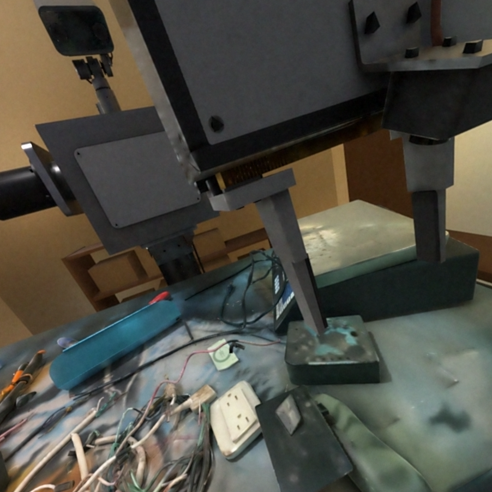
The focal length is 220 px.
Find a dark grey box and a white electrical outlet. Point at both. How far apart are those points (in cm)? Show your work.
Dark grey box: pixel (356, 357), depth ≈ 26.6 cm
White electrical outlet: pixel (234, 412), depth ≈ 26.6 cm
Difference in the image plane ≈ 16.0 cm
Depth difference = 26.6 - 26.6 = 0.0 cm
Distance = √(difference in the image plane² + depth difference²) = √(16.0² + 0.0²) = 16.0 cm
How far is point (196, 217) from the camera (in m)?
0.607
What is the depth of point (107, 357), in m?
0.416
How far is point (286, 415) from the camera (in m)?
0.216
